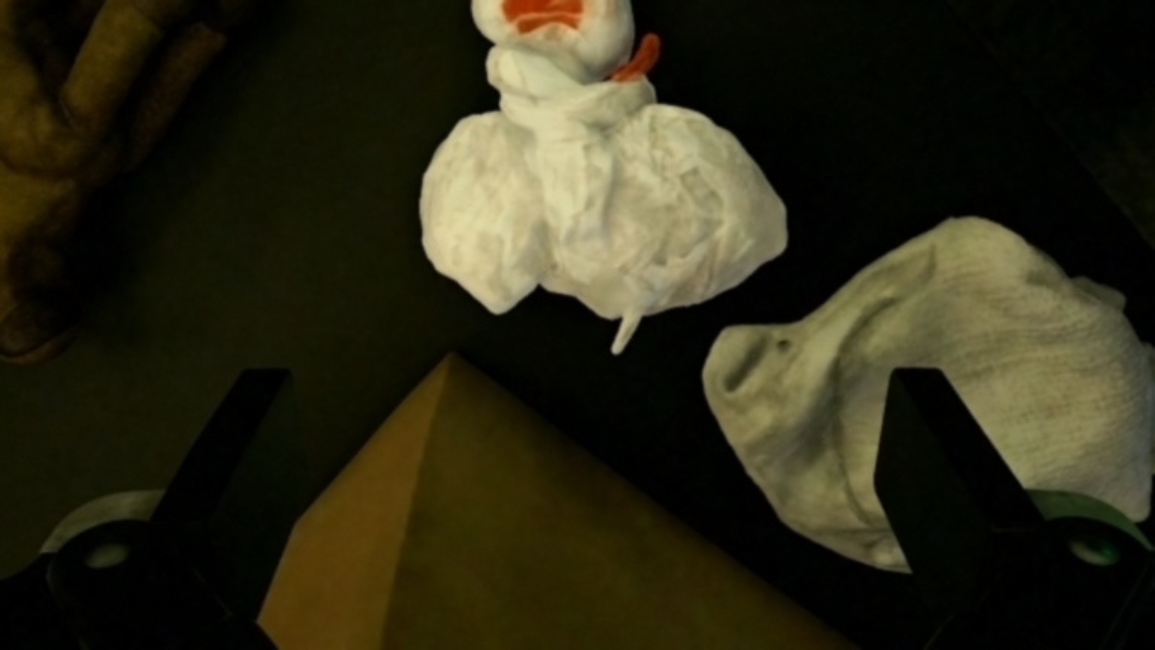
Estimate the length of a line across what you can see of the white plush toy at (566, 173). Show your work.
Actual size ≈ 11.7 cm
Opposite edges: (440, 272), (656, 103)
Size in the image = √((656 - 440)² + (272 - 103)²) = 274 px
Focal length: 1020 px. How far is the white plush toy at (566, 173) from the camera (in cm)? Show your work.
Depth = focal length · actual size / size in the image = 1020 · 11.7 / 274 = 43.6 cm
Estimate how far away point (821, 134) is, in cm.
46.0
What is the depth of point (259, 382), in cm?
13.9
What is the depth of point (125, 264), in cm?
48.2
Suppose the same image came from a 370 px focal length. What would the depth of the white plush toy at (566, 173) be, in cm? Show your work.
Depth = focal length · actual size / size in the image = 370 · 11.7 / 274 = 15.8 cm
